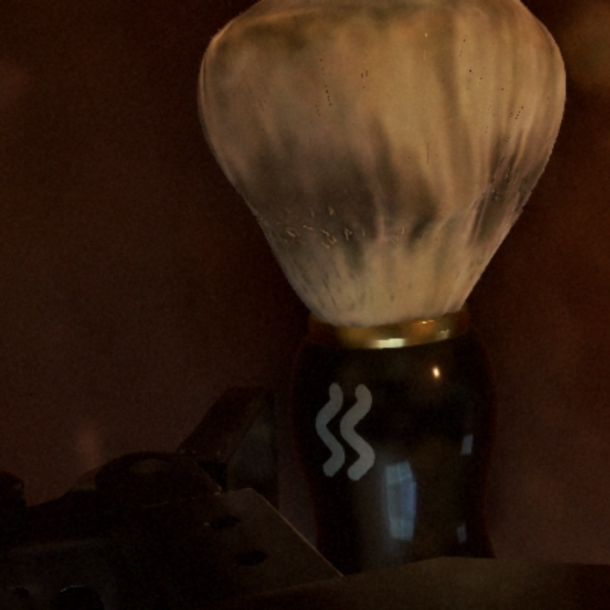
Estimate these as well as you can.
Required end-effector translation to the point at (37,31) in centimeters? Round it. Answer in a sentence.
Answer: Head 8 cm left, 6 cm up and 3 cm forward.
What left/right and up/down correction puts the point at (543,555) dead ahead of the jaws in centimeters? Round it. Reply in plain English.
Answer: Needs 1 cm right and 3 cm down to point at the point at (543,555).
Can you confirm the point at (52,473) lies to the right of the end effector? Return a boolean.
Answer: false
how much further forward from fingertips to the point at (543,555)
I need it in centimeters. Round it. Tell me briefly.
Answer: About 3 cm.
What is the depth value of the point at (52,473) in centimeters? Round it. Answer in a sentence.
Answer: Its depth is about 21 cm.
